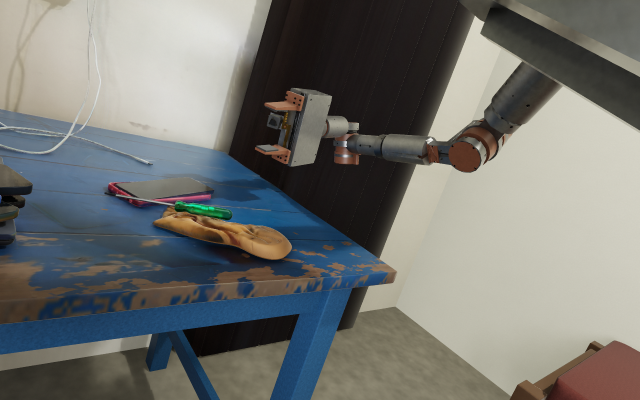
Give me the range from the camera to the green handled screwdriver @ (193,207). Measure in centimetres. 60.1 cm or so.
what is distance between the spot at pixel (381,226) and the green handled screwdriver @ (193,207)
Measure in centimetres. Somewhere around 126.3 cm.
In this picture, how far from the camera is the dark phone screen @ (185,184) in centimetres? Its depth is about 71.5 cm.
Guess how far the white charging cable @ (43,152) is from the lens. Measure in centimetres. 67.4 cm or so.
Not the pixel distance, the real one: how far is the dark phone screen @ (185,184) from the white charging cable @ (43,152) in centimetres? I'd say 24.6 cm.
Report the depth value at the spot at pixel (332,396). Measure in centimetres. It's about 143.7 cm away.
Looking at this photo, what's the depth of the yellow brown cloth @ (257,245) in centimetres? Maybe 53.8 cm.
How far back from the lens is the spot at pixel (293,53) in centimetres? 116.6 cm, roughly.
